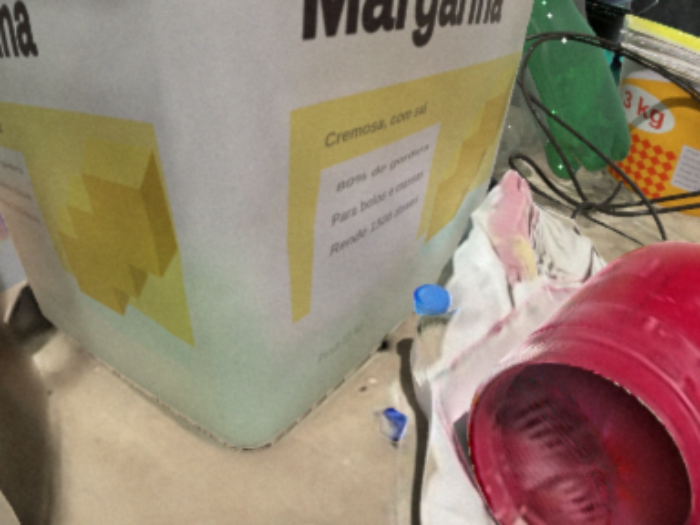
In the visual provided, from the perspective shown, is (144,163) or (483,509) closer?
(144,163)

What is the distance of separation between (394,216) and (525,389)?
0.091 meters

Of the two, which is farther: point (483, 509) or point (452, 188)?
point (452, 188)

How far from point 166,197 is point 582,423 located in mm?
157

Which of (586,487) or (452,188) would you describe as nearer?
(586,487)

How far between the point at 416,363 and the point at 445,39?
14.4 cm

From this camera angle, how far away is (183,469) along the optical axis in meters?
0.211

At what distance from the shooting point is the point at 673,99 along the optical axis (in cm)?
44.5

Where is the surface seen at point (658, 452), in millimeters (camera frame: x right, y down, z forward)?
(104, 58, 140)

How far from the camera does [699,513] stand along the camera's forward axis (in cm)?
11.8

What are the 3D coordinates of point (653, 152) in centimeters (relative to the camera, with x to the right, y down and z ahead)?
(33.0, -13.1, 48.8)

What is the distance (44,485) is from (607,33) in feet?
2.805

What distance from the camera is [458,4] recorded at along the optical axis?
185 millimetres

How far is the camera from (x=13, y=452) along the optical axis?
0.205 m

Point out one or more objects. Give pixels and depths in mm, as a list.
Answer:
- black power cord [547, 37]: 430 mm

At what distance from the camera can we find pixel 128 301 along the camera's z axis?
197mm

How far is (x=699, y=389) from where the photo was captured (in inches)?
5.20

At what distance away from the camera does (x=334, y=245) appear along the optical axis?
19.1 centimetres
